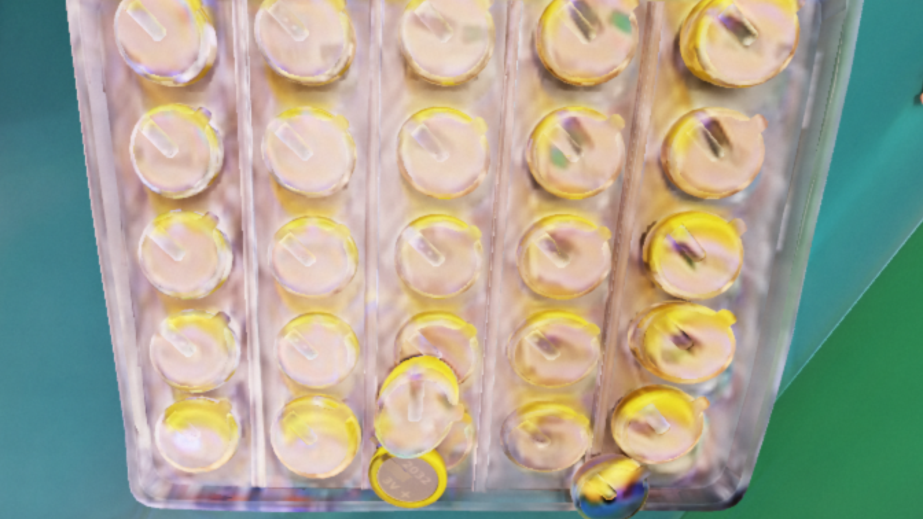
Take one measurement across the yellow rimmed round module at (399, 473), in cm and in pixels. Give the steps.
Real size: about 2.1 cm
Edge pixels: (369, 467), (446, 484)
Size in pixels = sqrt((446 - 369)^2 + (484 - 467)^2) = 79 px
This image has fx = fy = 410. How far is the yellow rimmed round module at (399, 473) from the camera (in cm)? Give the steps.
Depth = focal length * real size / size in pixels = 410 * 2.1 / 79 = 10.9 cm
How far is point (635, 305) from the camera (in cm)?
10.5
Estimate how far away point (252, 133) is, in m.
0.098
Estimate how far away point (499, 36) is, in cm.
9.3
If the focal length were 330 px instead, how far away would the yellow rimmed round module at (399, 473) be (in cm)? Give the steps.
Depth = focal length * real size / size in pixels = 330 * 2.1 / 79 = 8.8 cm
